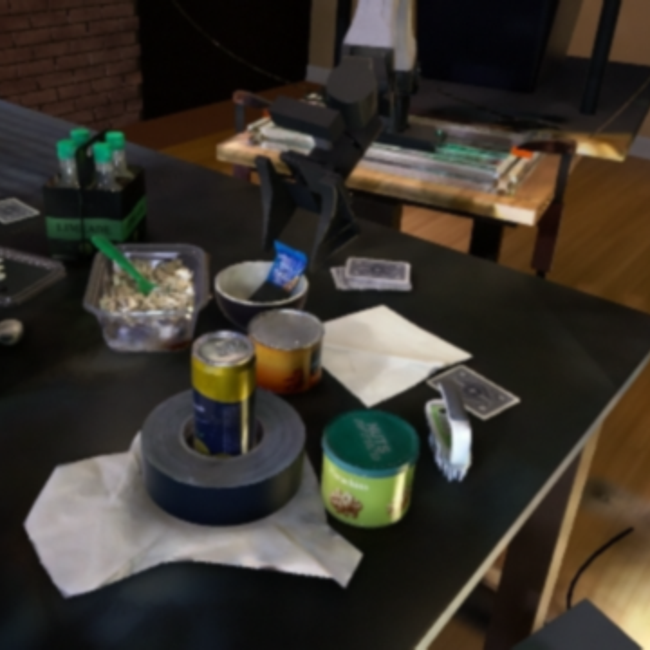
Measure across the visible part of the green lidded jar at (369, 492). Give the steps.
Real size ≈ 8.0 cm
Endpoints: (321, 486), (409, 498)
Size in pixels = sqrt((409 - 321)^2 + (498 - 486)^2) = 89 px
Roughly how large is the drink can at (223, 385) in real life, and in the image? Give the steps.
Real size ≈ 11.5 cm
Endpoints: (223, 330), (223, 458)
Size in pixels = 458 - 330 = 128 px
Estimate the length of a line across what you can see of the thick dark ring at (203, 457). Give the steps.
Real size ≈ 14.9 cm
Endpoints: (140, 457), (305, 457)
Size in pixels = 305 - 140 = 165 px
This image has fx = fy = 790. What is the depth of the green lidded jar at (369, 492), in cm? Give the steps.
Depth = focal length * real size / size in pixels = 790 * 8.0 / 89 = 71.0 cm
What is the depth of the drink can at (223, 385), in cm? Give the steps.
Depth = focal length * real size / size in pixels = 790 * 11.5 / 128 = 71.0 cm
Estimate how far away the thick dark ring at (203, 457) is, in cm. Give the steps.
Depth = focal length * real size / size in pixels = 790 * 14.9 / 165 = 71.3 cm
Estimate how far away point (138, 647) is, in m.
0.592
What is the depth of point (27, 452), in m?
0.778
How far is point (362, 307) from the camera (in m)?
1.055
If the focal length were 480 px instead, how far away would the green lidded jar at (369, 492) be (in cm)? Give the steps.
Depth = focal length * real size / size in pixels = 480 * 8.0 / 89 = 43.1 cm
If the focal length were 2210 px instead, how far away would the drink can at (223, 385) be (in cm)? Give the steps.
Depth = focal length * real size / size in pixels = 2210 * 11.5 / 128 = 198.6 cm
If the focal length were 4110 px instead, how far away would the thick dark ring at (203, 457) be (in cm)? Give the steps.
Depth = focal length * real size / size in pixels = 4110 * 14.9 / 165 = 371.1 cm
